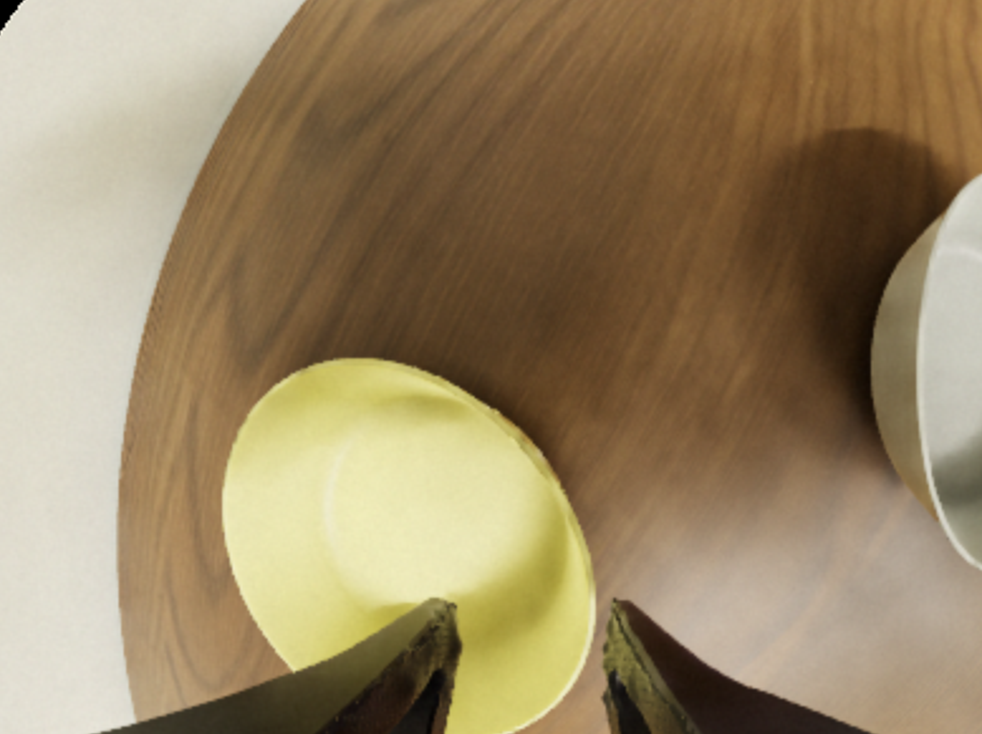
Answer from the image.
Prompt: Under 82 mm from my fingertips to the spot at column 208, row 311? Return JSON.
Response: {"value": false}

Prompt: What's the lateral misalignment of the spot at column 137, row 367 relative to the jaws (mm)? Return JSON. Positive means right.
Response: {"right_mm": -232}

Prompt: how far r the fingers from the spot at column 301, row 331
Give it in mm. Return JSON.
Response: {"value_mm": 141}

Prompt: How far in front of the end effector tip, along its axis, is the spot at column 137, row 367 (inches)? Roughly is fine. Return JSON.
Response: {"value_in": 5}

